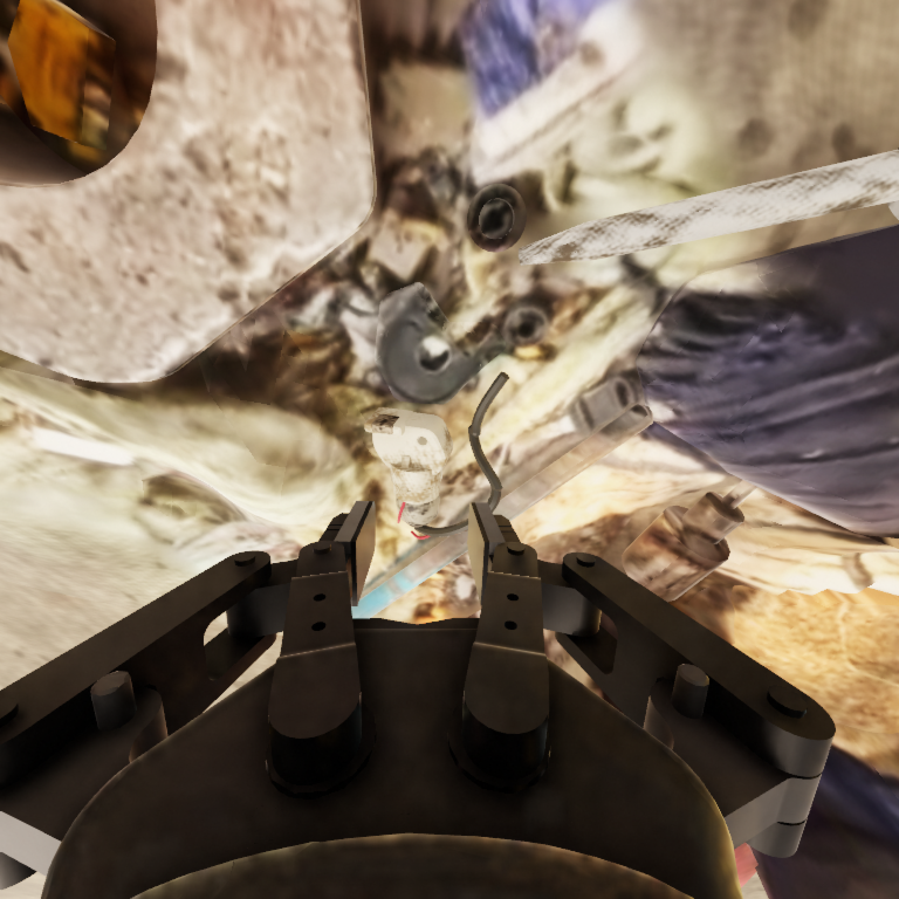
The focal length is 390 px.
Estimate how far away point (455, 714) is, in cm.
6.0
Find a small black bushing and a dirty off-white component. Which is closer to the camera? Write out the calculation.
Small black bushing: pixel (496, 201), depth ≈ 16.4 cm
Dirty off-white component: pixel (417, 443), depth ≈ 21.4 cm
Compare the depths: 16.4 < 21.4
Closer to the camera: small black bushing
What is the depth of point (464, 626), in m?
0.08
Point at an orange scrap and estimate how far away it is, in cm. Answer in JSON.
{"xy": [71, 47], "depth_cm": 14.0}
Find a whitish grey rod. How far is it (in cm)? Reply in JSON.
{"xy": [756, 204], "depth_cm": 14.7}
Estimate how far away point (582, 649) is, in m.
0.10
